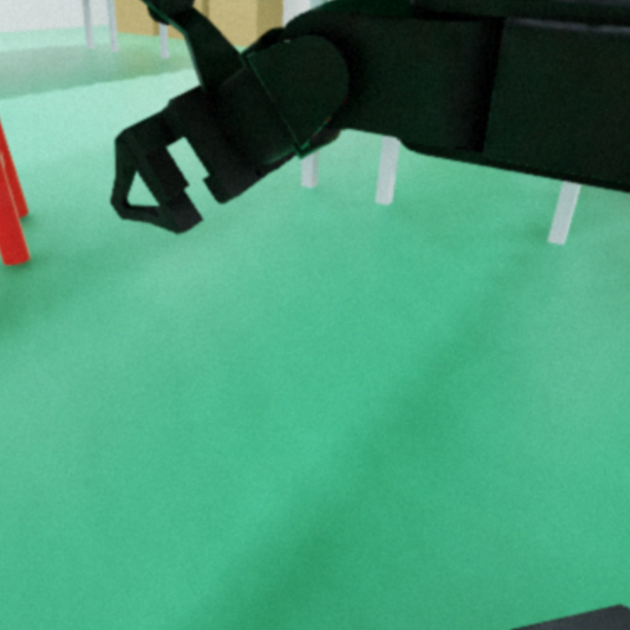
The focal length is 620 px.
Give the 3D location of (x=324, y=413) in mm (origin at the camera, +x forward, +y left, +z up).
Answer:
(1017, -14, -160)

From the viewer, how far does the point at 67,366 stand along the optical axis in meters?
1.08

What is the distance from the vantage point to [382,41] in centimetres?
29.0

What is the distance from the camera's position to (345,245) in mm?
1636

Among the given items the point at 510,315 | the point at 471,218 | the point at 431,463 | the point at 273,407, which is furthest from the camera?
the point at 471,218

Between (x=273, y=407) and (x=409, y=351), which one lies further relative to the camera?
(x=409, y=351)

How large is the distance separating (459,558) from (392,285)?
75.7cm

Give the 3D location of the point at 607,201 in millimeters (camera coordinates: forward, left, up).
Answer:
(2078, -954, 371)

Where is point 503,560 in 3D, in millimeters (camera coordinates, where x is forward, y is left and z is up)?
(787, -233, -305)

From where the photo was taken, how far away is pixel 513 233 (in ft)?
5.83

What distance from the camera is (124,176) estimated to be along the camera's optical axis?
1.245 ft

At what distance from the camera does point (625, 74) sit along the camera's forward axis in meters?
0.25

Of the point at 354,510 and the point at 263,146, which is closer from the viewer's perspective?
the point at 263,146

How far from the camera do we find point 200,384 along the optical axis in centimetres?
106.2

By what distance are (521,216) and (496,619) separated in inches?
55.68

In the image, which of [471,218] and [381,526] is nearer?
[381,526]

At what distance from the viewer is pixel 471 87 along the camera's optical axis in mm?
289

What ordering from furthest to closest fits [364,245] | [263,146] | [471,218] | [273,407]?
[471,218] → [364,245] → [273,407] → [263,146]

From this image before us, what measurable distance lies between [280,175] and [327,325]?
1.03m

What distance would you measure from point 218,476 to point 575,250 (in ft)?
4.05

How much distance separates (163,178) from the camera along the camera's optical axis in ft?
1.17

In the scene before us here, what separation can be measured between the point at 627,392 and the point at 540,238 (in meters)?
0.72

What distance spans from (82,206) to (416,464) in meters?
1.30
